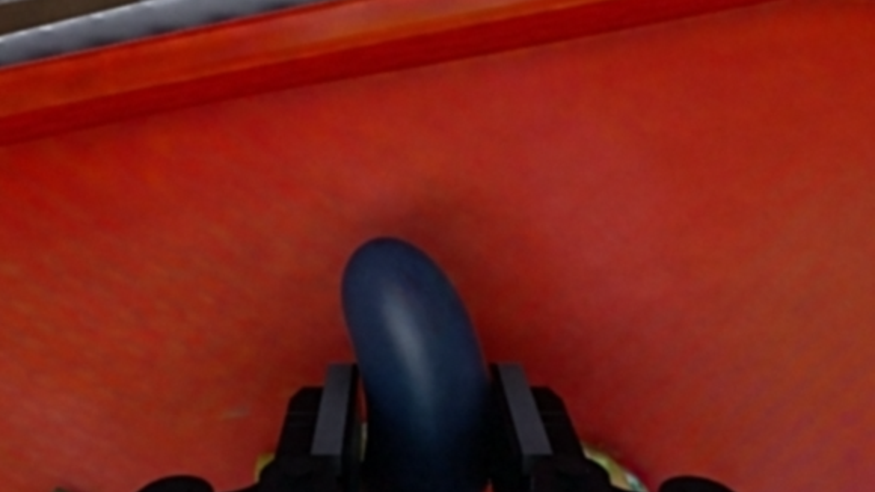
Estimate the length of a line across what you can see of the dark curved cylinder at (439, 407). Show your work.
Real size ≈ 2.4 cm
Opposite edges: (366, 412), (491, 405)
Size in the image = sqrt((491 - 366)^2 + (412 - 405)^2) = 125 px
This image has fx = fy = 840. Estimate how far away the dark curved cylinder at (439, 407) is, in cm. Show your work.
Depth = focal length * real size / size in the image = 840 * 2.4 / 125 = 16.1 cm
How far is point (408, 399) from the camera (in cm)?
15.4
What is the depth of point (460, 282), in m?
0.215
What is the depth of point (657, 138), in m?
0.200
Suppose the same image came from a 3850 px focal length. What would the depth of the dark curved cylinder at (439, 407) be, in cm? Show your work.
Depth = focal length * real size / size in the image = 3850 * 2.4 / 125 = 73.9 cm
